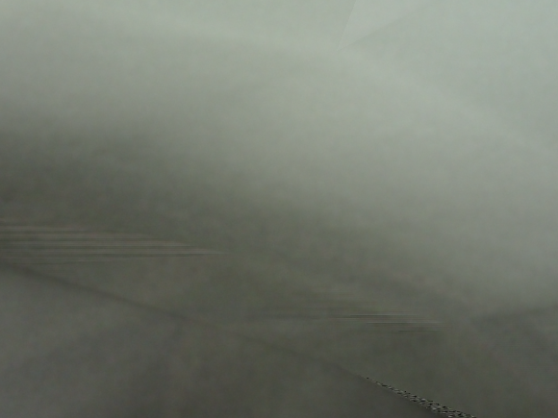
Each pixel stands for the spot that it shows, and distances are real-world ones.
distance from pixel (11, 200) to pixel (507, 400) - 1.5 cm
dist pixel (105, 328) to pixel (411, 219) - 1.3 cm
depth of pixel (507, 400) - 3.3 cm
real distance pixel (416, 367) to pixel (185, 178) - 1.0 cm
